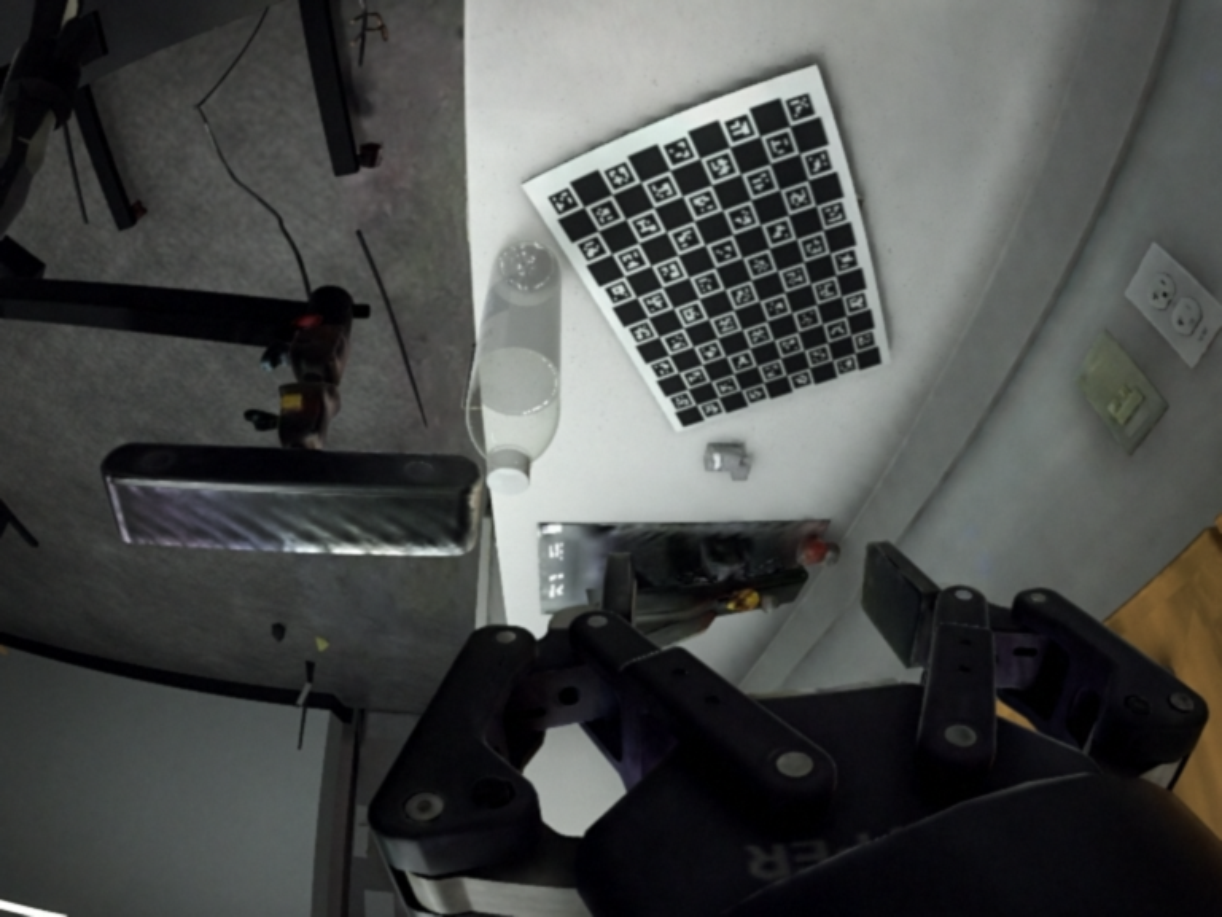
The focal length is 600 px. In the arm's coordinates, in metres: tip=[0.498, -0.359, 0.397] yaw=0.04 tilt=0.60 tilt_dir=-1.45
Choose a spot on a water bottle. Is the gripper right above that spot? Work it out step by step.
Water bottle: pixel (529, 352)
Spot straight below the gripper: (624, 113)
Offset right in the picture: about -0.092 m
Offset up in the picture: about -0.121 m
Picture right, in the arm's axes = (cos(yaw), sin(yaw)) = (cos(0.04), sin(0.04)) = (0.999, 0.040)
Picture up, in the arm's axes = (-sin(yaw), cos(yaw)) = (-0.040, 0.999)
Move = offset right * picture right + offset up * picture up = -0.092 * (0.999, 0.040) + (-0.121) * (-0.040, 0.999) = (-0.087, -0.125) m
Target = tip + move = (0.498, -0.359) + (-0.087, -0.125) = (0.411, -0.484) m
Length of the move = sqrt((-0.087)^2 + (-0.125)^2) = 0.152 m
Lined up (within 0.02 m)? 0.152 >= 0.02, so no
